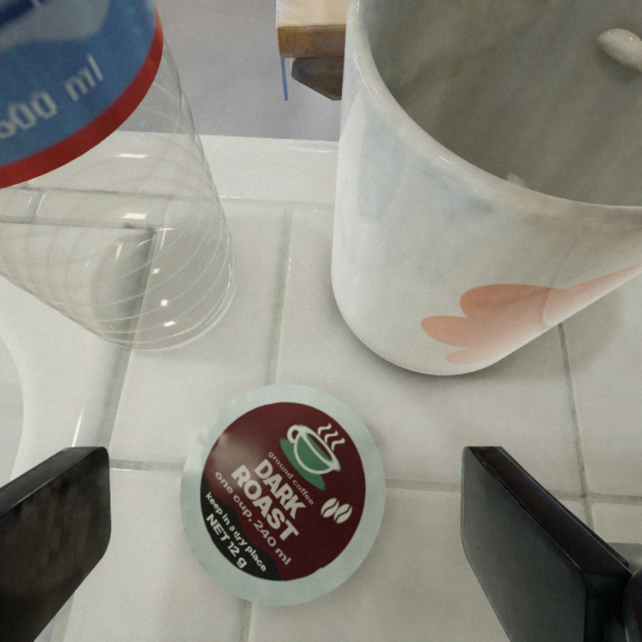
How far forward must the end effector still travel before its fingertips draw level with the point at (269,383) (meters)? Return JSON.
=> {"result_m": 0.065}
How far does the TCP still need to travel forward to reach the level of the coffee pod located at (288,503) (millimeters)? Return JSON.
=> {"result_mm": 7}
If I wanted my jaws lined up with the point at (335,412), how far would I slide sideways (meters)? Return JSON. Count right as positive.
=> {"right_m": 0.011}
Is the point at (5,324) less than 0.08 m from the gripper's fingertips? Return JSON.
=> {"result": false}
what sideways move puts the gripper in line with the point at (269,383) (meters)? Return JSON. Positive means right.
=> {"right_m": -0.012}
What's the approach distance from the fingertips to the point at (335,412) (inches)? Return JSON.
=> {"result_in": 0.7}
